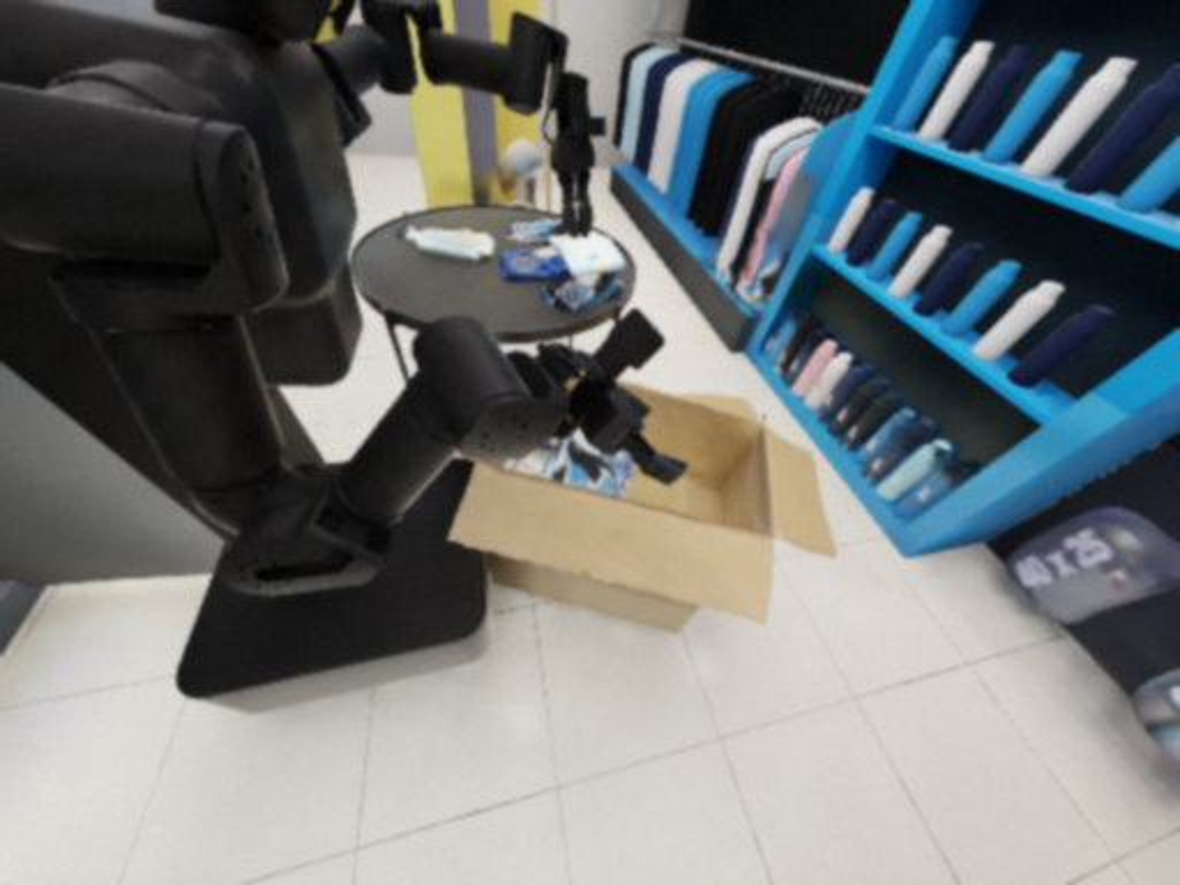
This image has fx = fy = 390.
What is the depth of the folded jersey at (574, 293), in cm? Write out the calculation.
Physical size ≈ 21.9 cm
Edge pixels: (542, 296), (621, 289)
Size in pixels = √((621 - 542)² + (296 - 289)²) = 79 px
Distance = focal length · physical size / size in pixels = 390 · 21.9 / 79 = 108.1 cm
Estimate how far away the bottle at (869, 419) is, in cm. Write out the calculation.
Physical size ≈ 30.0 cm
Edge pixels: (843, 448), (892, 394)
Size in pixels = √((892 - 843)² + (448 - 394)²) = 73 px
Distance = focal length · physical size / size in pixels = 390 · 30.0 / 73 = 160.3 cm
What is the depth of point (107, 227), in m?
0.235
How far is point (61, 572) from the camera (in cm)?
108.6
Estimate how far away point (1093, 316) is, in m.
1.020
